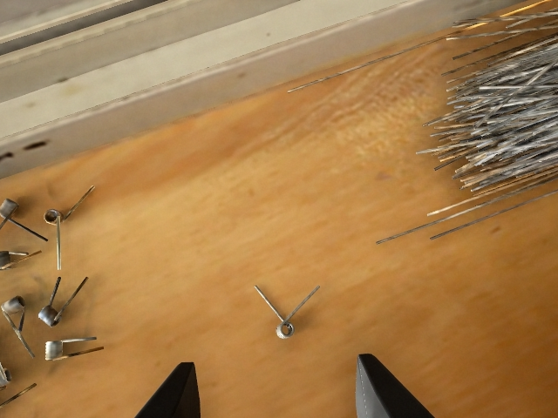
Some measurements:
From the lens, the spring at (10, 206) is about fourteen centimetres away.
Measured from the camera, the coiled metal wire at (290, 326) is fourteen centimetres away.
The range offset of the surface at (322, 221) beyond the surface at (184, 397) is five centimetres.
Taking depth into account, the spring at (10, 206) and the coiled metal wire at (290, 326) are eight centimetres apart.
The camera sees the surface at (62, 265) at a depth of fourteen centimetres.
